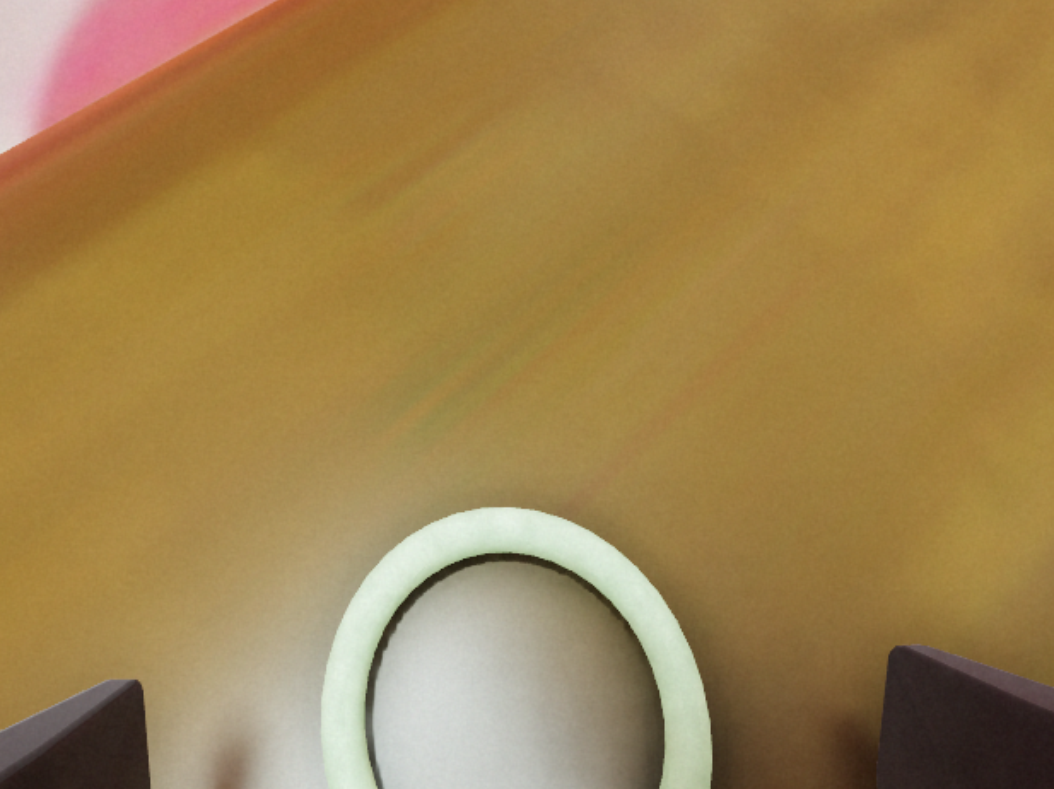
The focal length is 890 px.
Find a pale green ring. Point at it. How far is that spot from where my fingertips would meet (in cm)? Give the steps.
Where the fingertips would meet: at (513, 730), depth ≈ 7.6 cm
Pale green ring: at (342, 706), depth ≈ 9.2 cm
Forward = object depth - fingertip depth = 9.2 - 7.6 = 1.6 cm
Right of the fingertips ≈ -1.7 cm
Down from the fingertips ≈ 0.6 cm
Straight-line distance = sqrt(forward^2 + right^2 + down^2) = sqrt(1.6^2 + (-1.7)^2 + 0.6^2) = 2.4 cm
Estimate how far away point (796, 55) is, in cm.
15.0
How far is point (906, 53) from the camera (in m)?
0.149
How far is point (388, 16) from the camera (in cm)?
16.1
